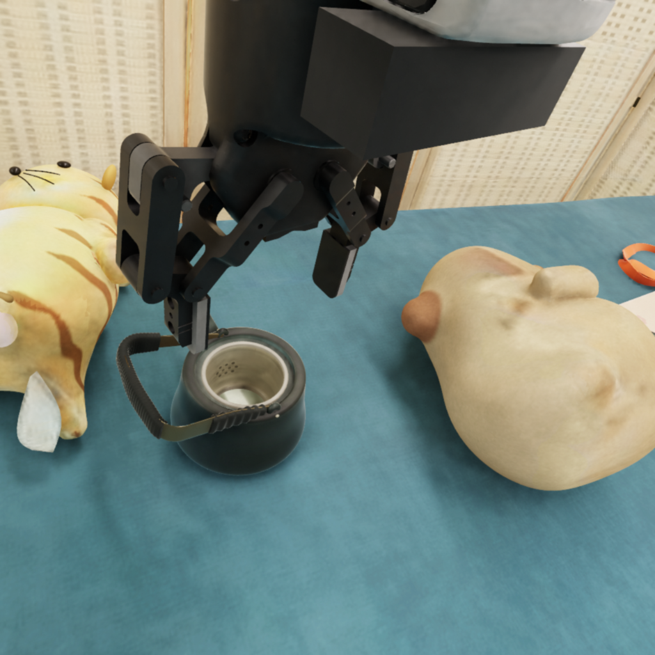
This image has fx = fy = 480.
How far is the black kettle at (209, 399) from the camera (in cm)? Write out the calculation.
Real size ~ 10.8 cm
Endpoints: (140, 417), (305, 375)
Apparent size = sqrt((305 - 140)**2 + (417 - 375)**2) = 170 px
Distance from the camera = focal length * real size / apparent size = 480 * 10.8 / 170 = 30.5 cm
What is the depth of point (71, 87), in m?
0.659
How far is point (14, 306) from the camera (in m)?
0.262
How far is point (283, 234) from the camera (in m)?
0.221
